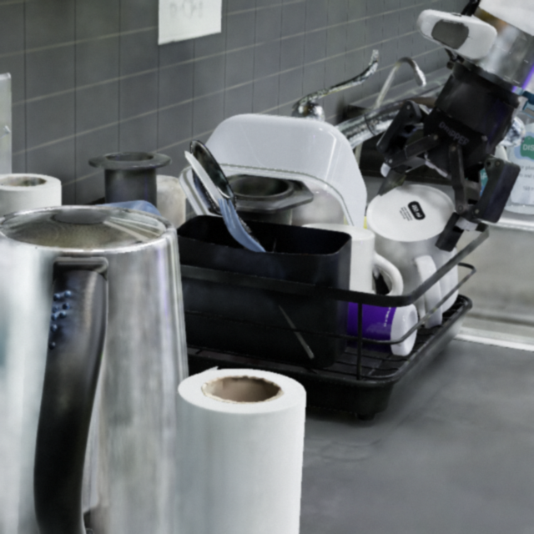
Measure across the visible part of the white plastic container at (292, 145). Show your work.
Real size ≈ 16.1 cm
Edge pixels: (217, 126), (365, 185)
Apparent size = √((365 − 217)² + (185 − 126)²) = 159 px
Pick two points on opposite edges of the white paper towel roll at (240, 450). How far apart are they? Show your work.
Real size ≈ 6.3 cm
Edge pixels: (176, 449), (302, 452)
Apparent size = √((302 − 176)² + (452 − 449)²) = 126 px
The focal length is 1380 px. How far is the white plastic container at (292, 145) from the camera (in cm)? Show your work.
Distance = focal length × real size ÷ apparent size = 1380 × 16.1 ÷ 159 = 139.7 cm
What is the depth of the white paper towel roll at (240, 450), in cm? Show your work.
Distance = focal length × real size ÷ apparent size = 1380 × 6.3 ÷ 126 = 69.0 cm
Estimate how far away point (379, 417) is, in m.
1.22
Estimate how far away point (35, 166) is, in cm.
137.1
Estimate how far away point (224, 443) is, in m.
0.67
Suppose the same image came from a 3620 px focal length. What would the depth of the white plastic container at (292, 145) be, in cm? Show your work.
Distance = focal length × real size ÷ apparent size = 3620 × 16.1 ÷ 159 = 366.6 cm
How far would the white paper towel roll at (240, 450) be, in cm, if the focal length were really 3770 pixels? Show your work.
Distance = focal length × real size ÷ apparent size = 3770 × 6.3 ÷ 126 = 188.5 cm
